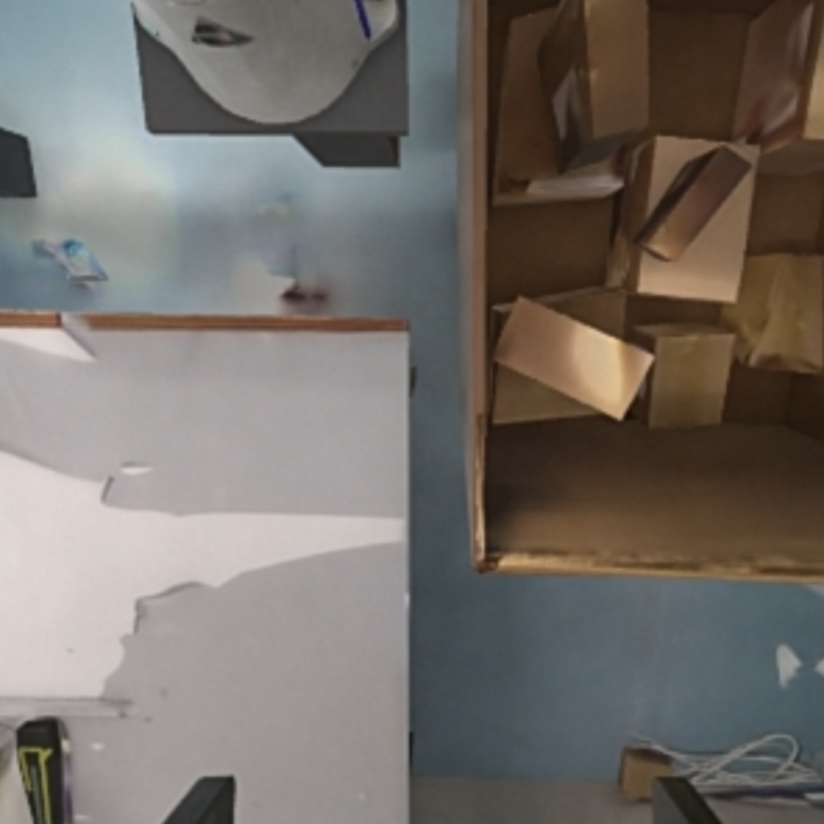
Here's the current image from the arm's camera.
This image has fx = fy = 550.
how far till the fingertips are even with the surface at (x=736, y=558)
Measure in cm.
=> Still 33.9 cm.
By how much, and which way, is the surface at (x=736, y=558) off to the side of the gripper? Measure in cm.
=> It's 24.7 cm right.
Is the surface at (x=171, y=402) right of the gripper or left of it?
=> Left for the surface at (x=171, y=402).
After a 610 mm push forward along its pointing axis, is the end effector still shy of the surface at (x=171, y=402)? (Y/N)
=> N
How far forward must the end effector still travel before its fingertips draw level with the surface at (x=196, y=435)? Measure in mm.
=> Close to 348 mm.
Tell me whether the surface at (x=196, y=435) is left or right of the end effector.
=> Left, as far as I can tell.
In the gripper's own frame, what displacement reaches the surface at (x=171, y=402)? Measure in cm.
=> Move 23.8 cm left, 14.6 cm up and 33.8 cm forward.
